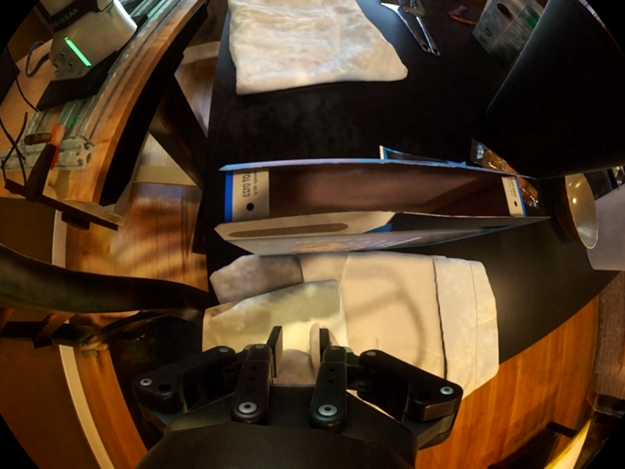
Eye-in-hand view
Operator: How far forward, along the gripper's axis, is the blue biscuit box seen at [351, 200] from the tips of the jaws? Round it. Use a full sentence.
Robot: To be level with the blue biscuit box seen at [351, 200], the gripper must still advance 5 centimetres.
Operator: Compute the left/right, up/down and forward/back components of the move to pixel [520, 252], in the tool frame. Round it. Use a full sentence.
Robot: The TCP reaches pixel [520, 252] after a tool-frame translation of 33 centimetres to the right, 5 centimetres up and 12 centimetres forward.
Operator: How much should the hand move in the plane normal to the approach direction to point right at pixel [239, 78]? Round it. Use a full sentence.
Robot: The sideways and vertical offset from the gripper's axis to pixel [239, 78] is 9 centimetres to the left and 28 centimetres up.
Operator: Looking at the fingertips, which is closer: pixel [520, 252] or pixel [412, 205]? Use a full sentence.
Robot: Between pixel [520, 252] and pixel [412, 205], my fingertips are closest to pixel [412, 205].
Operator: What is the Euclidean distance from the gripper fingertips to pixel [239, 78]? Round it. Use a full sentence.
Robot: The separation between the fingertips and pixel [239, 78] measures 31 centimetres.
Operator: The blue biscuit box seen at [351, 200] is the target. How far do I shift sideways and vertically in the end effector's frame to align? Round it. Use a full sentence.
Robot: In the gripper frame, pointing the fingers straight at the blue biscuit box seen at [351, 200] calls for a shift of 4 centimetres to the right and 11 centimetres up.
